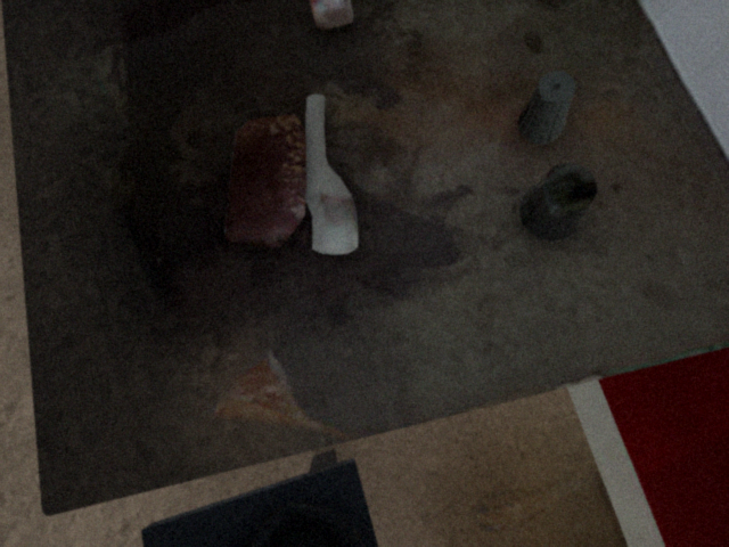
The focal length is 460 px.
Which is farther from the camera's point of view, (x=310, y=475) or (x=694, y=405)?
(x=694, y=405)

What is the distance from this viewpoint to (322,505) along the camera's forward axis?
0.659ft

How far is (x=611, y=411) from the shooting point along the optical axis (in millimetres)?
803

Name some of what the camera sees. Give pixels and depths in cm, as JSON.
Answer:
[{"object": "grey ribbed cylinder", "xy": [534, 117], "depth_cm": 32.8}, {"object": "reddish-brown block", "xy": [277, 156], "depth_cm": 35.6}]

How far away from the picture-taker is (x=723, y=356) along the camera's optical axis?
0.550 meters

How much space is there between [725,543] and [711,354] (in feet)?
0.920

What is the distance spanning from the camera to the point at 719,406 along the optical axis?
57.5cm

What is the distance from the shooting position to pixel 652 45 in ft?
1.160

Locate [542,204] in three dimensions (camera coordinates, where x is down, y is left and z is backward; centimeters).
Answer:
(-4.5, -11.7, -29.9)

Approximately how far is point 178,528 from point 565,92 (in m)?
0.334

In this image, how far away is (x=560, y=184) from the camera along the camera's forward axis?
11.49 inches

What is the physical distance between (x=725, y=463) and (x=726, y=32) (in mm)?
547

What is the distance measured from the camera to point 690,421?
2.060 feet

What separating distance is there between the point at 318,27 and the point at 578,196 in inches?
10.49

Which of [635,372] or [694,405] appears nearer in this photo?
[694,405]

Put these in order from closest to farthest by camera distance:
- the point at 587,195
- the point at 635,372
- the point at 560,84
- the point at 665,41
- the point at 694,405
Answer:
the point at 587,195 → the point at 560,84 → the point at 665,41 → the point at 694,405 → the point at 635,372

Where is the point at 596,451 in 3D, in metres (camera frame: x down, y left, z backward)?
(0.345, -0.448, -0.883)

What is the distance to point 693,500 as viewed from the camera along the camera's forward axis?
0.663 meters
